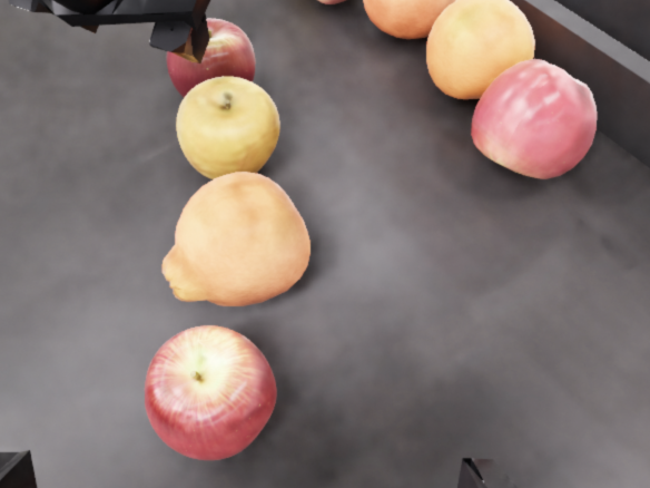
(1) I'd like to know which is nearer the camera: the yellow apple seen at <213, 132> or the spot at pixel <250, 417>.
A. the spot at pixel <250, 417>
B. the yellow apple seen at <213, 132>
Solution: A
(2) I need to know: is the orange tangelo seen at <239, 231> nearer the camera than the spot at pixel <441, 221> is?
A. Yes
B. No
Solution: A
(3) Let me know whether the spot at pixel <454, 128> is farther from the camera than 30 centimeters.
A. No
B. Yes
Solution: B
